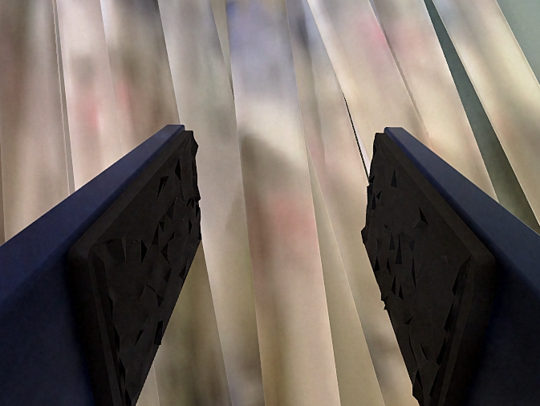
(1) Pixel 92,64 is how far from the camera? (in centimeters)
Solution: 12.7 cm.
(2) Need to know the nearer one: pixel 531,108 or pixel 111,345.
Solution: Pixel 111,345.
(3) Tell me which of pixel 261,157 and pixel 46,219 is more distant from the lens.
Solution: Pixel 261,157.
